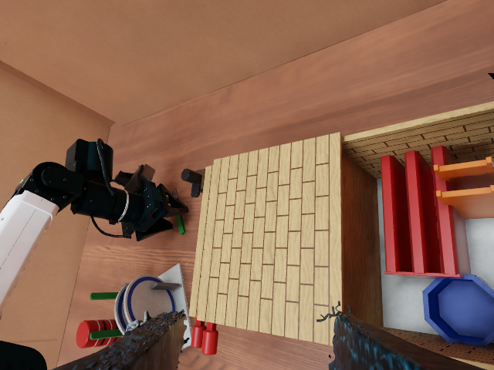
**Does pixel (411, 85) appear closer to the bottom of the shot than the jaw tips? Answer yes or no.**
No.

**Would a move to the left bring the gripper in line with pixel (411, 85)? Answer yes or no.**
No.

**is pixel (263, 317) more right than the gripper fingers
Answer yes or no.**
Yes.

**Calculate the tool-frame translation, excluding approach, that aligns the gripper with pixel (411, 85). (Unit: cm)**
21.5 cm right, 11.3 cm up.

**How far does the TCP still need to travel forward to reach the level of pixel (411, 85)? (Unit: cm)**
35.9 cm.

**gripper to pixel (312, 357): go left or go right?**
Right.

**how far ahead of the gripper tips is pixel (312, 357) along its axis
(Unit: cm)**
28.6 cm.

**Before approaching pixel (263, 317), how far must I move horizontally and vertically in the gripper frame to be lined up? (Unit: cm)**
1.3 cm right, 11.7 cm down.

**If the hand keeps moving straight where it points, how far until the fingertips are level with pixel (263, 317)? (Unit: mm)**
193 mm.

